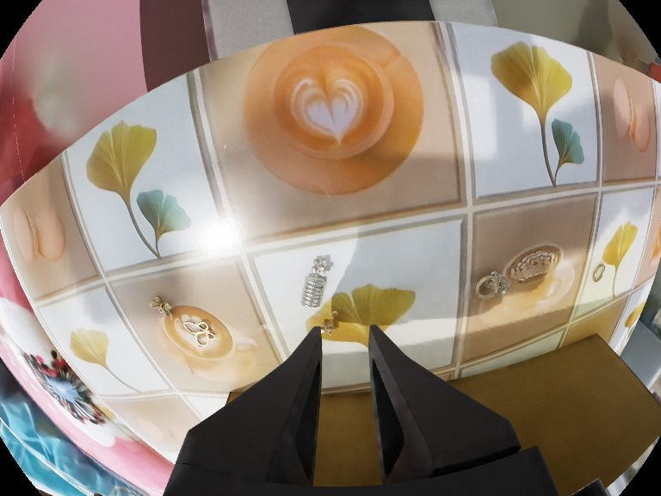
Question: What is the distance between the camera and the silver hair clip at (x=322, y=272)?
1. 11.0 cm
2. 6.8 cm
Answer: 1

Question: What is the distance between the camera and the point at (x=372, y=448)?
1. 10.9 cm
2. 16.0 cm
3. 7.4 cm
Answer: 1

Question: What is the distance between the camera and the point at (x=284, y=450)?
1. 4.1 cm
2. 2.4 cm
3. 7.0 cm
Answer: 1

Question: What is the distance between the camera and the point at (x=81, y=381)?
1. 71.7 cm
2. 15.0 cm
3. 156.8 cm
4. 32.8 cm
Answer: 2

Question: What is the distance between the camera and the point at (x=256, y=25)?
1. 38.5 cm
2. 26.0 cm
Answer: 2

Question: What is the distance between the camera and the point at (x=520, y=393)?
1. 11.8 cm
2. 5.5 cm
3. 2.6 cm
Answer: 1

